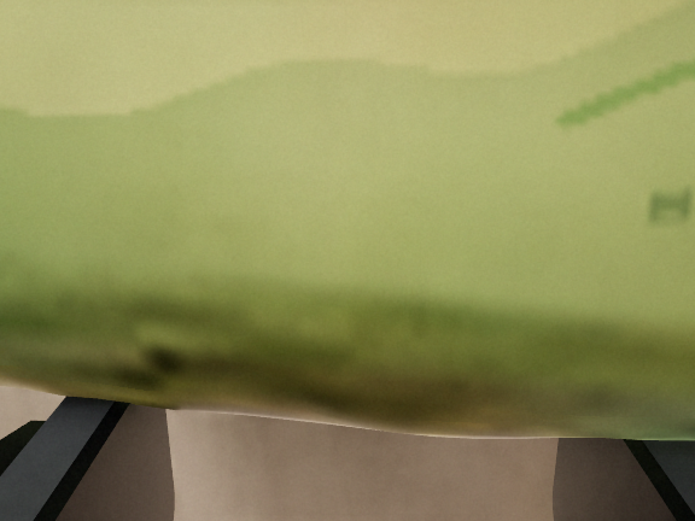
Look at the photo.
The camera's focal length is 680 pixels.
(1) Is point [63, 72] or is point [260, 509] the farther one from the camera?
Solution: Point [260, 509], it's more distant.
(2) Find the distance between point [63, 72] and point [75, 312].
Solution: About 19 millimetres, straight-line.
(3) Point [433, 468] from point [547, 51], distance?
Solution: 121 millimetres or so.
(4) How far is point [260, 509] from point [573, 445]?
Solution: ~104 millimetres
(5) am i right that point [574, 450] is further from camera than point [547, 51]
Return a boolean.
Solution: true
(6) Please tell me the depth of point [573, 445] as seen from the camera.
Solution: It's 71 millimetres away.
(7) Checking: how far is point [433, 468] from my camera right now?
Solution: It's 150 millimetres away.
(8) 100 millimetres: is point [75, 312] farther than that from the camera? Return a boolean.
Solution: false
